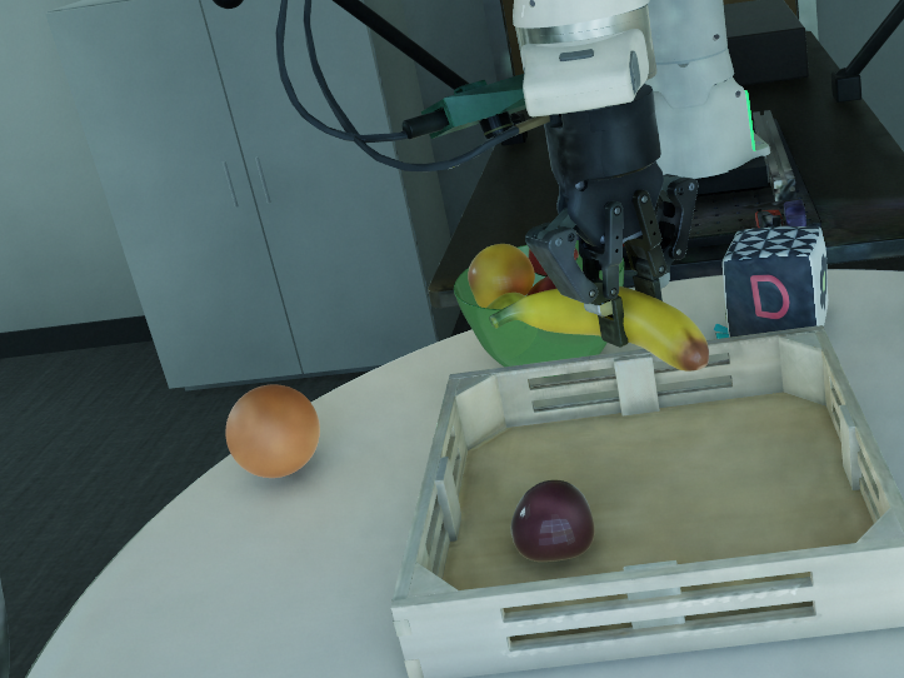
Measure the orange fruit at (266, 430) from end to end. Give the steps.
Actual size ≈ 7.1 cm
Edges: (226, 430), (320, 430)
Size in the image = 320 - 226 = 94 px
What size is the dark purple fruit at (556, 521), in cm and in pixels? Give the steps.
Actual size ≈ 5.3 cm
Edges: (511, 521), (593, 521)
Size in the image = 593 - 511 = 82 px
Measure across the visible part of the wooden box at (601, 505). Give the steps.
Actual size ≈ 29.9 cm
Edges: (410, 528), (890, 472)
Size in the image = √((890 - 410)² + (528 - 472)²) = 483 px
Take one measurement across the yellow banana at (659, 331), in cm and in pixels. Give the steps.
Actual size ≈ 3.4 cm
Edges: (649, 351), (673, 307)
Size in the image = √((673 - 649)² + (351 - 307)²) = 50 px
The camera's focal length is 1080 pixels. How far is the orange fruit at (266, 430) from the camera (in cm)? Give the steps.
Distance from the camera = focal length × actual size / size in the image = 1080 × 7.1 / 94 = 81.6 cm
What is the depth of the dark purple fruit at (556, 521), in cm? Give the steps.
Distance from the camera = focal length × actual size / size in the image = 1080 × 5.3 / 82 = 69.8 cm
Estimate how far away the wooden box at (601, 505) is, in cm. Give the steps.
Distance from the camera = focal length × actual size / size in the image = 1080 × 29.9 / 483 = 66.9 cm
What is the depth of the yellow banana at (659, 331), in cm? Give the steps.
Distance from the camera = focal length × actual size / size in the image = 1080 × 3.4 / 50 = 73.4 cm
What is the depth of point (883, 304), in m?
0.994
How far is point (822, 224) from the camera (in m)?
1.247
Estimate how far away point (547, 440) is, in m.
0.847
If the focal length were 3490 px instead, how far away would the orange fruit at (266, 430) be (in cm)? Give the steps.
Distance from the camera = focal length × actual size / size in the image = 3490 × 7.1 / 94 = 263.6 cm
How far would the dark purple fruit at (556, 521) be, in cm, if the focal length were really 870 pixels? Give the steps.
Distance from the camera = focal length × actual size / size in the image = 870 × 5.3 / 82 = 56.2 cm
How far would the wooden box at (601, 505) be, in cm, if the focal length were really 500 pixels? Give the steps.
Distance from the camera = focal length × actual size / size in the image = 500 × 29.9 / 483 = 31.0 cm
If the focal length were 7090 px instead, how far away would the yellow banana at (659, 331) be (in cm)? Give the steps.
Distance from the camera = focal length × actual size / size in the image = 7090 × 3.4 / 50 = 482.1 cm
